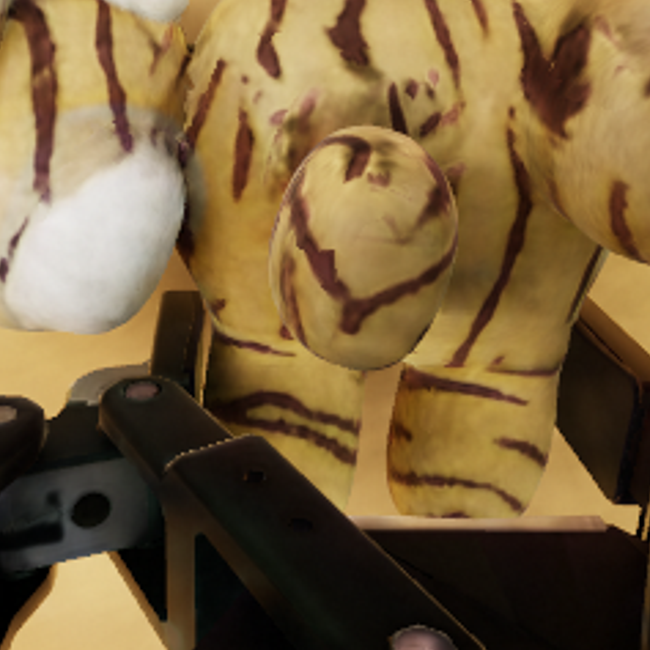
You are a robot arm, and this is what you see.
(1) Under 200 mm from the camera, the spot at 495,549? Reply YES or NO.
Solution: YES
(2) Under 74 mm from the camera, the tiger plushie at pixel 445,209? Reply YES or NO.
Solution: NO
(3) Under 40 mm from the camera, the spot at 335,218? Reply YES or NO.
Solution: NO
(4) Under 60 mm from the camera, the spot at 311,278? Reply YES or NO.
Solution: NO
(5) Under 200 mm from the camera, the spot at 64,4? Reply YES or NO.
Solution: YES
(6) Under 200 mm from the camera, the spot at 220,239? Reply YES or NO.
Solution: YES
